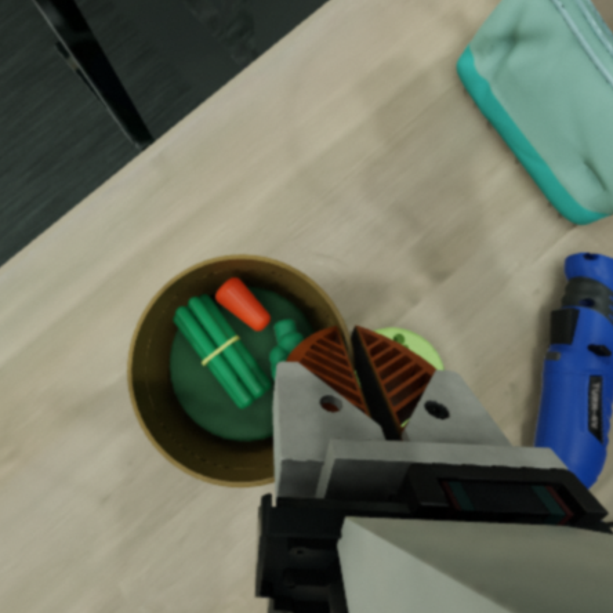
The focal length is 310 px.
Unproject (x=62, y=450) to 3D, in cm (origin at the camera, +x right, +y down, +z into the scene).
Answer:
(-24.2, 14.1, 26.6)

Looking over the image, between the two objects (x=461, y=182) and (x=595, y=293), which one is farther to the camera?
(x=461, y=182)

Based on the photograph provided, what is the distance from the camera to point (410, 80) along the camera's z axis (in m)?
0.36

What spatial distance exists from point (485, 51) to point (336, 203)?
195 mm

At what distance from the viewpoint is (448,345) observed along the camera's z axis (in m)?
0.33

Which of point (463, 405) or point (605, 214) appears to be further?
point (605, 214)

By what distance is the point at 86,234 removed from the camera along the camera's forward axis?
0.969 feet

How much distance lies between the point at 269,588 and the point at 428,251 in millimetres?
308

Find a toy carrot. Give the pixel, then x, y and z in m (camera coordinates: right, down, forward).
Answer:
[256,316], at (-0.037, 0.007, 0.201)

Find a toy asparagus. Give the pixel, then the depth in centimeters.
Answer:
(254, 383), 19.3 centimeters

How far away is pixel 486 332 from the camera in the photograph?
1.096 feet

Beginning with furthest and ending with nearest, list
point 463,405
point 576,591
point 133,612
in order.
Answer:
point 133,612 > point 463,405 > point 576,591

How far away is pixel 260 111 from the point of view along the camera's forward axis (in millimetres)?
337

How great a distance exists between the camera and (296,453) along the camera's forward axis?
109mm

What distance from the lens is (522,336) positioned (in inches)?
13.30

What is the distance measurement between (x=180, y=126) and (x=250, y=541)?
1.397 feet

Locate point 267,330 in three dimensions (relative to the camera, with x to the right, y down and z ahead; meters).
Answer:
(-0.032, 0.017, 0.216)

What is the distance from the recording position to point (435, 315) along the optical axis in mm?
330

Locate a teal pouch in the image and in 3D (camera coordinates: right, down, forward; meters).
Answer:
[583,127], at (0.223, -0.150, 0.308)

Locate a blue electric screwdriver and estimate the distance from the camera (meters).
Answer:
[597,298], 0.311 meters

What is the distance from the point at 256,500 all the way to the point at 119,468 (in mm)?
135
